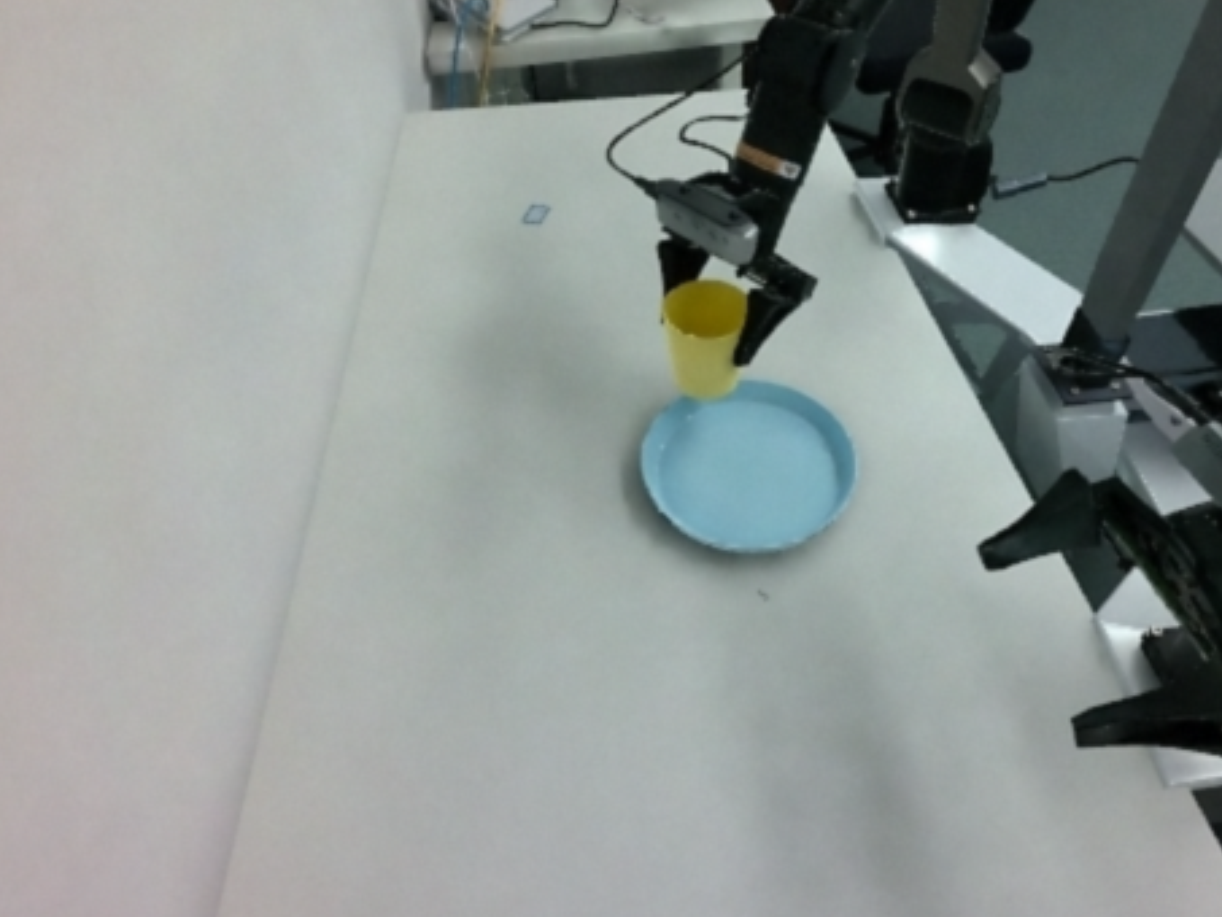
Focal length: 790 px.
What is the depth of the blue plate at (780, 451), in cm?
67.6
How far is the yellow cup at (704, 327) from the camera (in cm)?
67.6
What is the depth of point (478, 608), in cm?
60.1
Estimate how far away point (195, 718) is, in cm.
46.2
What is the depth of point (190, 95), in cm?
53.2
